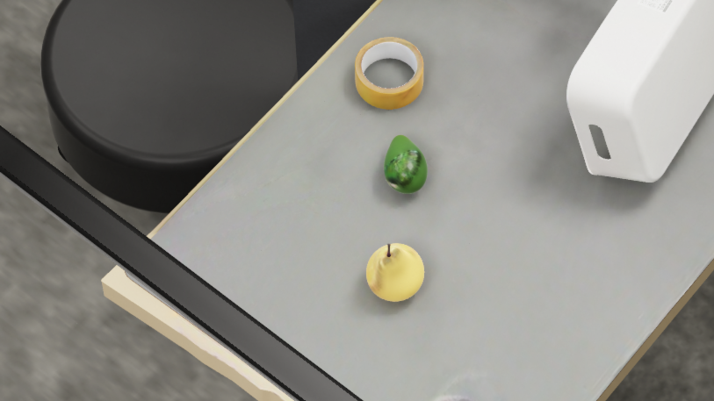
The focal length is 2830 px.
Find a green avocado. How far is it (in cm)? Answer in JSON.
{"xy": [412, 177], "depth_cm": 380.2}
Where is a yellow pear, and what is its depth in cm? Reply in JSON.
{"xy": [406, 275], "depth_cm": 371.5}
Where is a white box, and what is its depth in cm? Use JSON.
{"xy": [641, 78], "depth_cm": 369.1}
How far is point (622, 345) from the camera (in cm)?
373.9
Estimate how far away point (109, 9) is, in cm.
466.8
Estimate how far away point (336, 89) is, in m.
3.931
